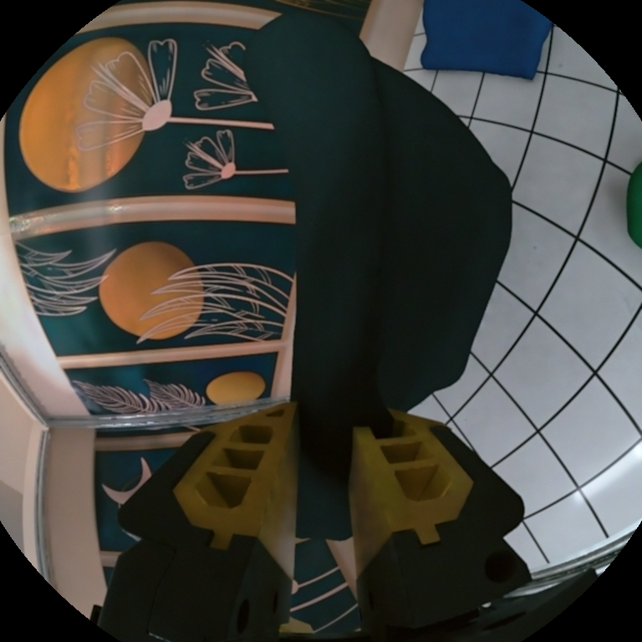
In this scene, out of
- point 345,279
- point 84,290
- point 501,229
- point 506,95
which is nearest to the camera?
point 345,279

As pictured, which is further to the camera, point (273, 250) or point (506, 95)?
point (273, 250)

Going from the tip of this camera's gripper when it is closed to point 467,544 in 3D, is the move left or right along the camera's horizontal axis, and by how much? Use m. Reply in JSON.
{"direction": "right", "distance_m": 0.022}

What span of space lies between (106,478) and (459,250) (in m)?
0.894

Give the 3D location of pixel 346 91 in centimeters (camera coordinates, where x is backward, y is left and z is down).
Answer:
(-5.4, -0.7, -6.5)

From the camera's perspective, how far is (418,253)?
0.357 feet

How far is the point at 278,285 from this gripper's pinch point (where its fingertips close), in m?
0.491

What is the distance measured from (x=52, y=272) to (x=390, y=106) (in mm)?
591

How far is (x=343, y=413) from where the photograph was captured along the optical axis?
0.068 m

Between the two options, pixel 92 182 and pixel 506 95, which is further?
pixel 92 182

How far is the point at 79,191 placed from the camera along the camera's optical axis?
26.0cm

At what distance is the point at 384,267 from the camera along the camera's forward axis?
4.08 inches

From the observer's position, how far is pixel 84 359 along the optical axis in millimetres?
443

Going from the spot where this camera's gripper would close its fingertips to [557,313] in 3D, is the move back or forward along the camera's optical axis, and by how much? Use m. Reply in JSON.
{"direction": "forward", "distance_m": 0.108}

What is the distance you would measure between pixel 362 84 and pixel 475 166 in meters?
0.094

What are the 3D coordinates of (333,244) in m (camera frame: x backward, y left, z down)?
(-0.066, -0.003, -0.020)

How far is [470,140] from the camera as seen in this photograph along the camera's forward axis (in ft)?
0.332

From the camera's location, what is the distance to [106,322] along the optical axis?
0.426 metres

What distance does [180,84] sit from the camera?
0.773 feet

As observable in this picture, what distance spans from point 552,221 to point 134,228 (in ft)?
1.979

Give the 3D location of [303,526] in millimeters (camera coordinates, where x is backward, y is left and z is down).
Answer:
(-95, 8, 95)

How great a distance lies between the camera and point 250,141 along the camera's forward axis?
1.138 feet

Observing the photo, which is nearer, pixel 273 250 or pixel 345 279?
pixel 345 279

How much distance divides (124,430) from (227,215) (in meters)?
0.707

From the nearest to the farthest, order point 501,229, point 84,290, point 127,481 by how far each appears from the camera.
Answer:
point 501,229, point 84,290, point 127,481

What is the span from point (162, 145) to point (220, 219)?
0.567ft

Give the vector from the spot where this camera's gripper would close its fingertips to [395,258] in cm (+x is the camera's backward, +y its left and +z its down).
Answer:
(-1.2, -3.2, -6.0)
